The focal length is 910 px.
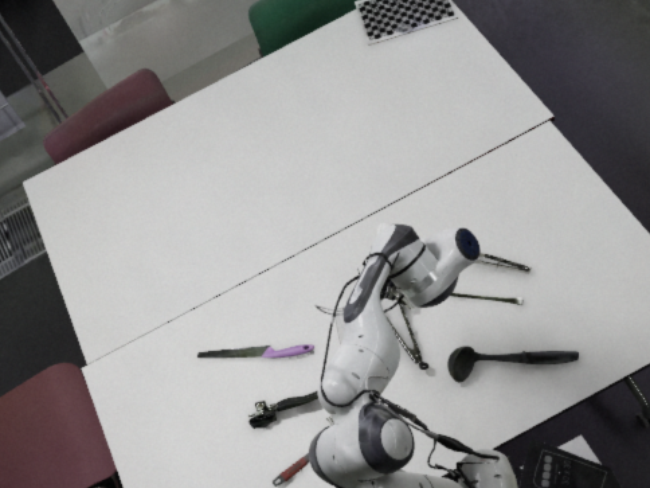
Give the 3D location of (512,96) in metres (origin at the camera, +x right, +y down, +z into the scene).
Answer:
(0.550, -0.434, 2.703)

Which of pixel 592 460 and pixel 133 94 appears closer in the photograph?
pixel 592 460

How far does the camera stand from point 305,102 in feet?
9.379

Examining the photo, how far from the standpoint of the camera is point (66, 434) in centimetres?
273.5

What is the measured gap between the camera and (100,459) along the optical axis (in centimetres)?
267.2

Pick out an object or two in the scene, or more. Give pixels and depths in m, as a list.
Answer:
- maroon chair (47, 413): 2.788 m
- black plastic ladle (466, 360): 2.283 m

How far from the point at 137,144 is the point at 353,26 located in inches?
31.61

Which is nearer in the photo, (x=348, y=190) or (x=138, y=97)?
(x=348, y=190)

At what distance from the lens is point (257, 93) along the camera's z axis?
9.588 ft

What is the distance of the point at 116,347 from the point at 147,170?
24.20 inches

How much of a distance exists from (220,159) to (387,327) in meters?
1.292

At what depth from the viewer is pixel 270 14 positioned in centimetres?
312.5

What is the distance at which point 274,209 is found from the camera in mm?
2668

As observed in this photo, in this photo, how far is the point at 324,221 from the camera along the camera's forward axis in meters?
2.609

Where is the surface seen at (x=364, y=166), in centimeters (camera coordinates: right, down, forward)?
(11.6, -22.9, 268.2)

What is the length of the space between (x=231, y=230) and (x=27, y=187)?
2.462 ft

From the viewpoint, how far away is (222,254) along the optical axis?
2.621m
